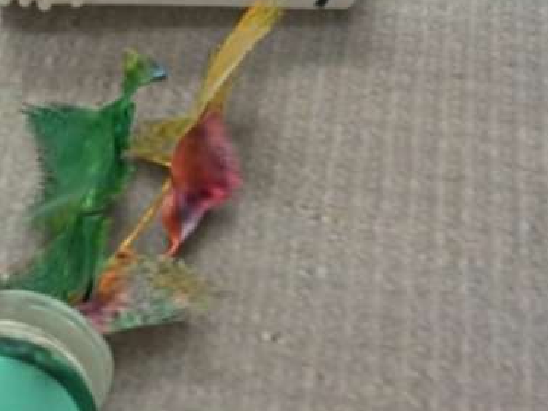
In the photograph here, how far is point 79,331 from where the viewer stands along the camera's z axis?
45.4 centimetres

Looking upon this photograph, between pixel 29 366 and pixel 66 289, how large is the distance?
0.161ft

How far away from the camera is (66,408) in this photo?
44.6 centimetres

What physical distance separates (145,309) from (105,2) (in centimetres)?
16.2

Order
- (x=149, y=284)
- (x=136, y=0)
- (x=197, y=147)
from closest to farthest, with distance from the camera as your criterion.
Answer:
(x=149, y=284)
(x=197, y=147)
(x=136, y=0)

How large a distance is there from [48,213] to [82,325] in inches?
3.17

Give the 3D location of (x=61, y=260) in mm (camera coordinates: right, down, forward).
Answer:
(-55, 14, 511)

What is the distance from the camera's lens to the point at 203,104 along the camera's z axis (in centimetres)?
56.8

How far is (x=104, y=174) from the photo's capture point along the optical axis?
1.742 feet

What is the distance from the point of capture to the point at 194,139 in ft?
1.804

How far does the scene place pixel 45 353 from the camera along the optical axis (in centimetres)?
44.4

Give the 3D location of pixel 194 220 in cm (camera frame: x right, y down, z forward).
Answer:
(-2.2, 0.4, 53.6)

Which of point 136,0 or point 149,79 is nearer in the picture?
point 149,79

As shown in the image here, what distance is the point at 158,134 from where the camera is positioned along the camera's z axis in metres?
0.569

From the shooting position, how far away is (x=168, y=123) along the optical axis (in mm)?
574

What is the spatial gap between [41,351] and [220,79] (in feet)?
0.483

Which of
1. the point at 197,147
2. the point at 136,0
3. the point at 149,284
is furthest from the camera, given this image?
the point at 136,0

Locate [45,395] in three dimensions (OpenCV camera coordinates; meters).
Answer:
(-0.052, 0.043, 0.445)

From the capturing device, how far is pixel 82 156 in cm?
55.1

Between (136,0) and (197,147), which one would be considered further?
(136,0)

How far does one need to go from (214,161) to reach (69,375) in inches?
4.76

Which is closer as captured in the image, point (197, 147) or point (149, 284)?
point (149, 284)

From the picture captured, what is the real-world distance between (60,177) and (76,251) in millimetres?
49
